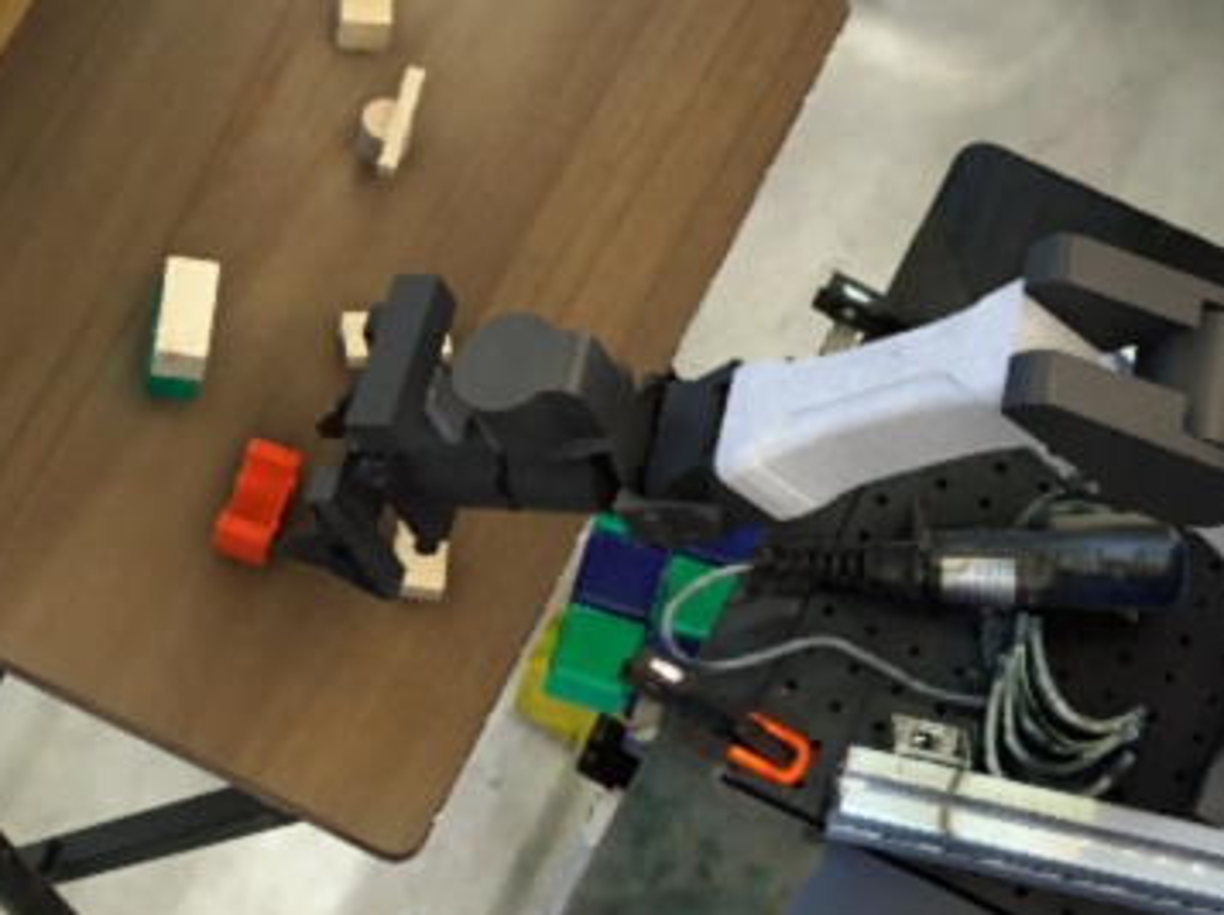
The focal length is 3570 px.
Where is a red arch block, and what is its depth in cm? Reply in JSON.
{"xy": [245, 529], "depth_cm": 196.3}
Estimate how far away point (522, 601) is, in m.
1.980
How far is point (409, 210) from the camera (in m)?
2.092
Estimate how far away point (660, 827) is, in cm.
189.6
